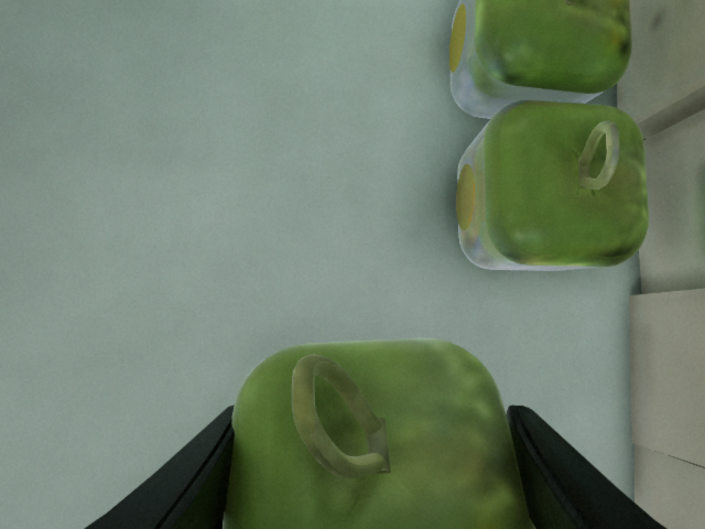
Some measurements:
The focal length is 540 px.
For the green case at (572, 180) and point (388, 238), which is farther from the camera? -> point (388, 238)
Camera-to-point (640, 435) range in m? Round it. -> 0.17m
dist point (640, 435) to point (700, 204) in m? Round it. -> 0.08m
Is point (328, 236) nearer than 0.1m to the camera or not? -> no
